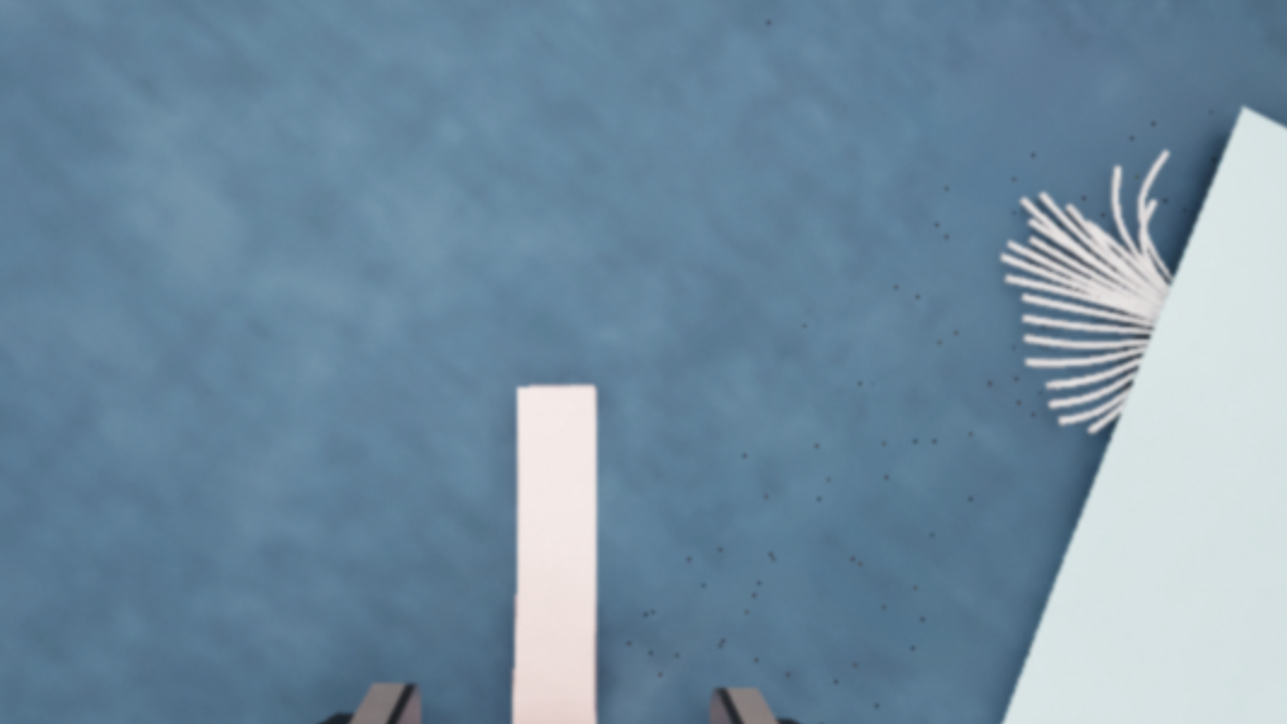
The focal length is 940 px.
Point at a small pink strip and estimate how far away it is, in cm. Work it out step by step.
Pixel: (561, 628)
Edge pixels: (517, 564), (596, 563)
Size in pixels = √((596 − 517)² + (564 − 563)²) = 79 px
Physical size ≈ 1.5 cm
Depth = focal length × physical size ÷ size in pixels = 940 × 1.5 ÷ 79 = 17.8 cm
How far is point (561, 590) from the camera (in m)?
0.18
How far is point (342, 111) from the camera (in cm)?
18.6
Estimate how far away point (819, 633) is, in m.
0.18
